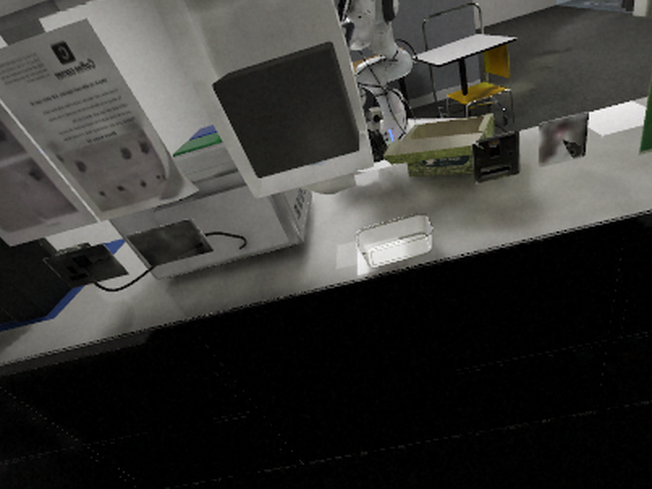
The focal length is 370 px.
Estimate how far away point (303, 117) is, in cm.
63.5
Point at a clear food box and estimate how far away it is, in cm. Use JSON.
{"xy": [411, 233], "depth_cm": 92.2}
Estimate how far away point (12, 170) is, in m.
0.66
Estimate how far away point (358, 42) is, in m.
1.21
